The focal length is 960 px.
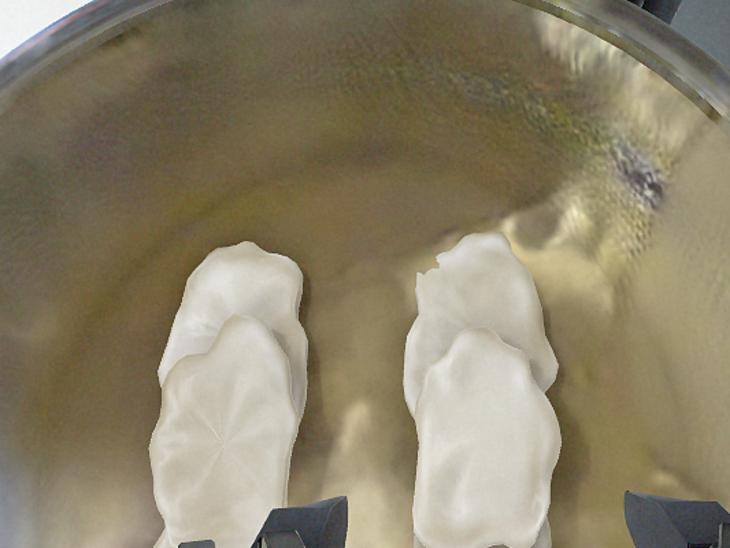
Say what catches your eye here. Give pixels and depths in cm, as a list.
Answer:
- battered slice [464, 396]: 31.4 cm

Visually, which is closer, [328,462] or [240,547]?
[240,547]

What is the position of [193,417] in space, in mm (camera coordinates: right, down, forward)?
(-56, 47, 318)

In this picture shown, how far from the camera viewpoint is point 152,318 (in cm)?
35.4

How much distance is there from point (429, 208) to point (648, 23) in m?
0.11

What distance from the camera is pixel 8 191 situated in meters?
0.30

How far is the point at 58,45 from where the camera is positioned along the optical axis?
0.976ft

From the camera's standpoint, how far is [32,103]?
0.30 m

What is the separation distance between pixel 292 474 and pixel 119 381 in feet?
0.24

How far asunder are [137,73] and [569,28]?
136 mm

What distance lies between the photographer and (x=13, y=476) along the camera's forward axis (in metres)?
0.33

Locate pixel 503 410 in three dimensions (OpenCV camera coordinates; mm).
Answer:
(45, 44, 310)

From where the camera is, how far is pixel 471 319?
0.33 meters

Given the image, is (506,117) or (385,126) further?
(385,126)

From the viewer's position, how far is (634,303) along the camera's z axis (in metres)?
0.34

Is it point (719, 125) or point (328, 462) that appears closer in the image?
point (719, 125)

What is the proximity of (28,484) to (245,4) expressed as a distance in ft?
0.58

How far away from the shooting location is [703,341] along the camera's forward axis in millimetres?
310
